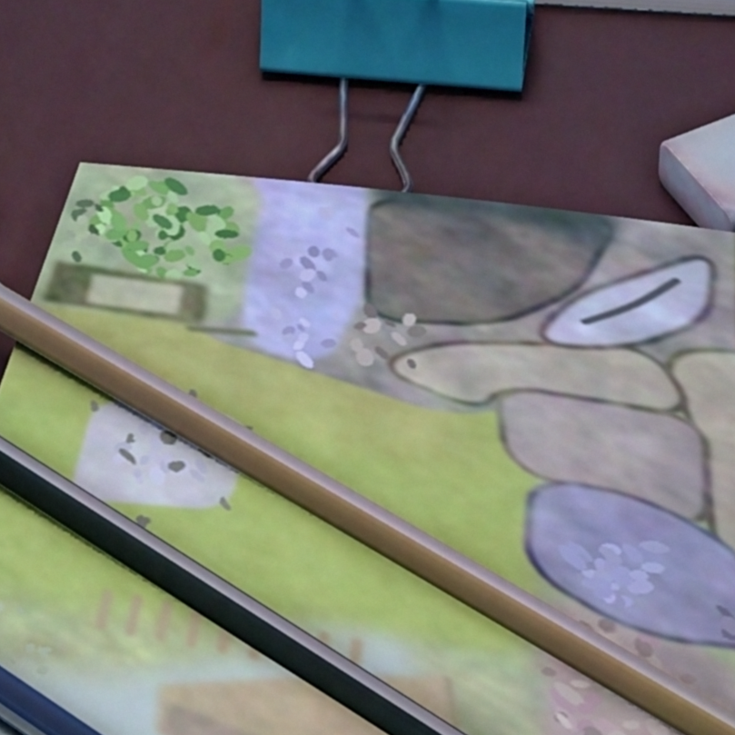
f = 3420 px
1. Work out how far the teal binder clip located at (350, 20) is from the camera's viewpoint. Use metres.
Depth: 0.641 m.
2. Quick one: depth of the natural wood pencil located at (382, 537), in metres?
The depth is 0.542 m.
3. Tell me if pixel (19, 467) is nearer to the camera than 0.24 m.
No
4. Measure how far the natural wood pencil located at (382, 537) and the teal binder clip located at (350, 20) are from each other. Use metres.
The distance is about 0.135 m.
